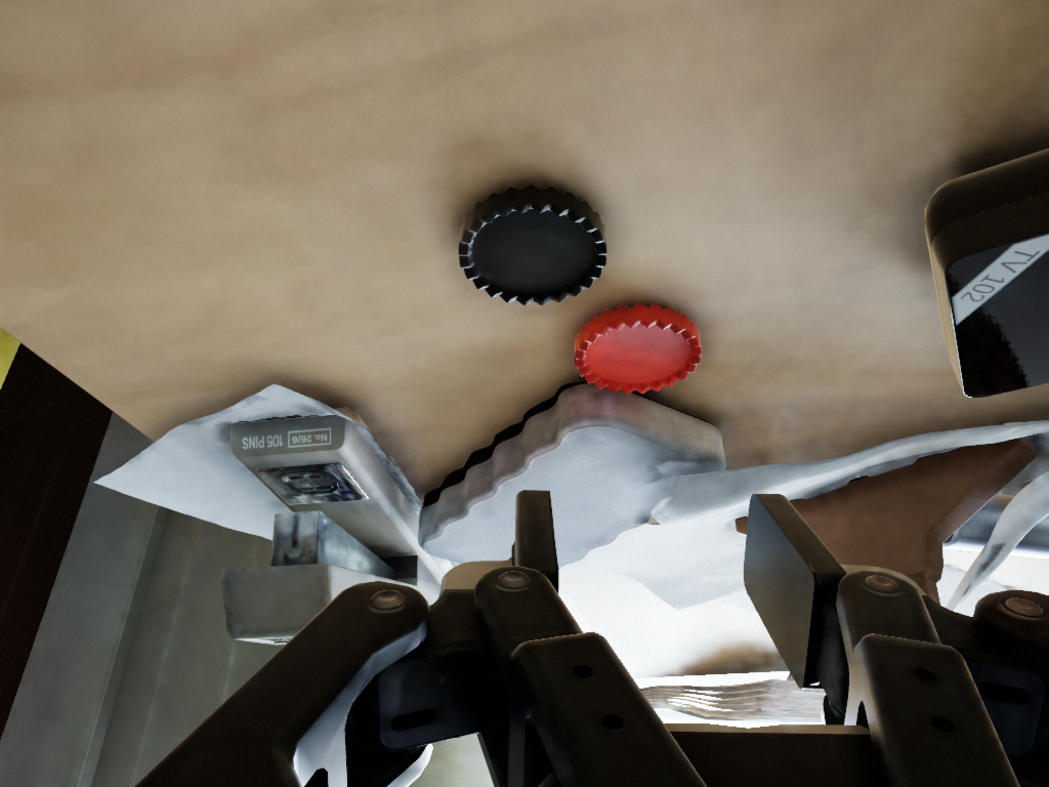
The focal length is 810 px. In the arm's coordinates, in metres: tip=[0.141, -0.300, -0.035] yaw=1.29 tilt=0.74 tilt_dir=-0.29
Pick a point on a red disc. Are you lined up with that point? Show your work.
Red disc: pixel (601, 354)
Where the gripper would land if lowered straight down: (631, 330)
Gap right in the picture ≈ -0.006 m
Gap up in the picture ≈ -0.010 m
Picture right, in the arm's axes = (cos(yaw), sin(yaw)) = (cos(1.29), sin(1.29)) = (0.277, 0.961)
Picture up, in the arm's axes = (-sin(yaw), cos(yaw)) = (-0.961, 0.277)
Move = gap right * picture right + gap up * picture up = -0.006 * (0.277, 0.961) + (-0.010) * (-0.961, 0.277) = (0.008, -0.009) m
Goal = tip + move = (0.141, -0.300) + (0.008, -0.009) = (0.149, -0.309) m
Length of the move = sqrt(0.008^2 + (-0.009)^2) = 0.012 m
Lined up (within 0.02 m)? 0.012 < 0.02, so yes
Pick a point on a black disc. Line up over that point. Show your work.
Black disc: pixel (531, 259)
Where the gripper would land if lowered straight down: (631, 330)
Gap right in the picture ≈ -0.026 m
Gap up in the picture ≈ 0.025 m
Picture right, in the arm's axes = (cos(yaw), sin(yaw)) = (cos(1.29), sin(1.29)) = (0.277, 0.961)
Picture up, in the arm's axes = (-sin(yaw), cos(yaw)) = (-0.961, 0.277)
Move = gap right * picture right + gap up * picture up = -0.026 * (0.277, 0.961) + 0.025 * (-0.961, 0.277) = (-0.031, -0.018) m
Goal = tip + move = (0.141, -0.300) + (-0.031, -0.018) = (0.110, -0.318) m
Length of the move = sqrt((-0.031)^2 + (-0.018)^2) = 0.036 m
Lined up already (within 0.02 m)? 0.036 >= 0.02, so no
